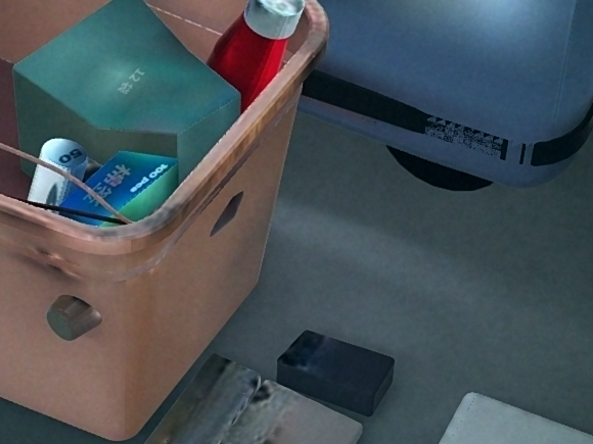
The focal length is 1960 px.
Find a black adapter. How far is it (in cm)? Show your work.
Location: (334, 371)
Edge pixels: (283, 352), (387, 389)
Apparent size = sqrt((387 - 283)^2 + (389 - 352)^2) = 110 px
Real size: about 8.6 cm
Depth = focal length * real size / apparent size = 1960 * 8.6 / 110 = 153.2 cm
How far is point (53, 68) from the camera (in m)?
1.452
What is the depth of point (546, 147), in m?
1.532
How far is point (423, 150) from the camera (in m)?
1.583
